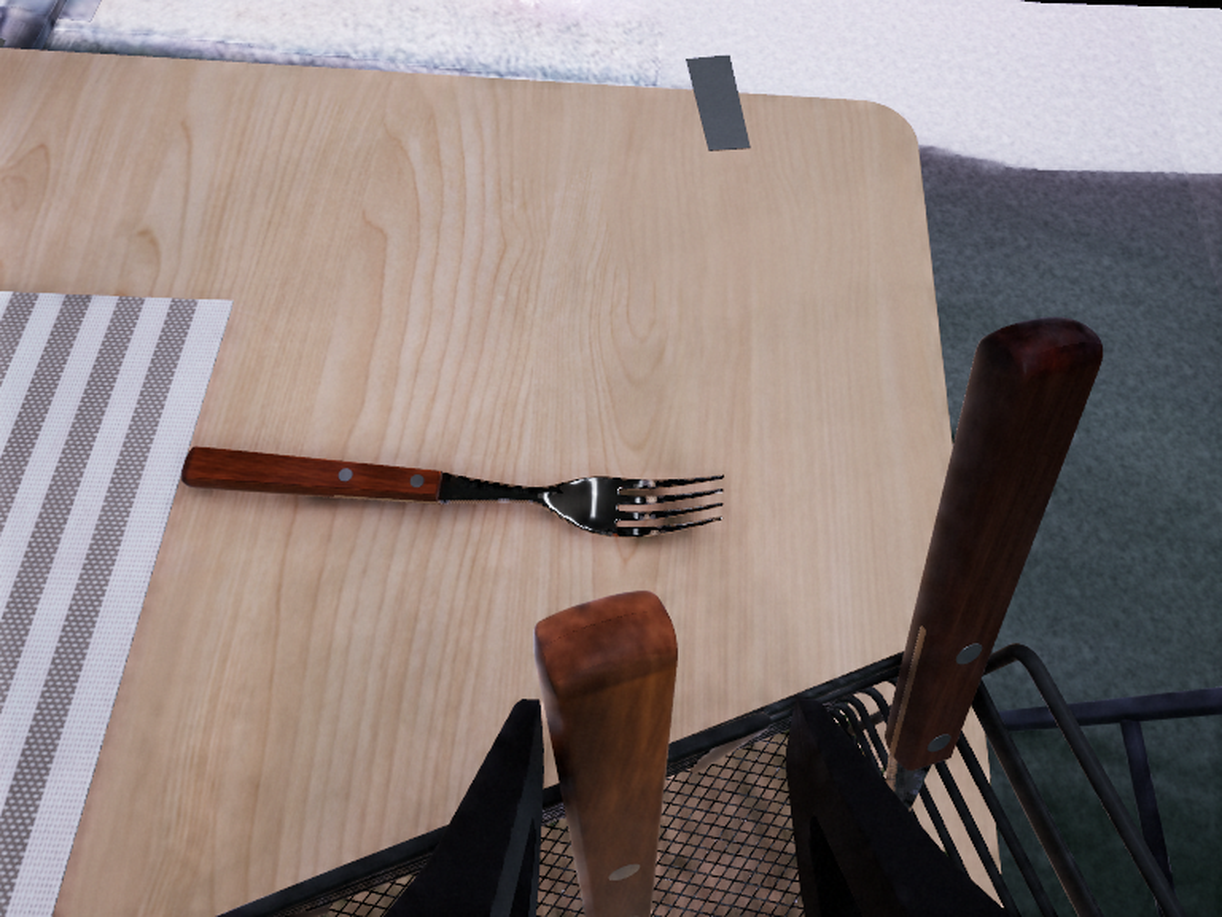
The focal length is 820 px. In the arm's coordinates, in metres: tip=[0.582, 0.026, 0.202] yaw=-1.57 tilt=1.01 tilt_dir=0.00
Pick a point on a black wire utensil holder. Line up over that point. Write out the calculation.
Black wire utensil holder: pixel (699, 747)
Spot straight below the gripper: (628, 781)
Error right in the picture ≈ 0.007 m
Error up in the picture ≈ -0.002 m
Picture right, in the arm's axes = (cos(yaw), sin(yaw)) = (cos(-1.57), sin(-1.57)) = (0.001, -1.000)
Picture up, in the arm's axes = (-sin(yaw), cos(yaw)) = (1.000, 0.001)
Move = error right · picture right + error up · picture up = 0.007 · (0.001, -1.000) + (-0.002) · (1.000, 0.001) = (-0.002, -0.007) m
Target = tip + move = (0.582, 0.026) + (-0.002, -0.007) = (0.580, 0.019) m
Distance to move = √((-0.002)² + (-0.007)²) = 0.007 m
Lined up already (within 0.02 m)? 0.007 < 0.02, so yes
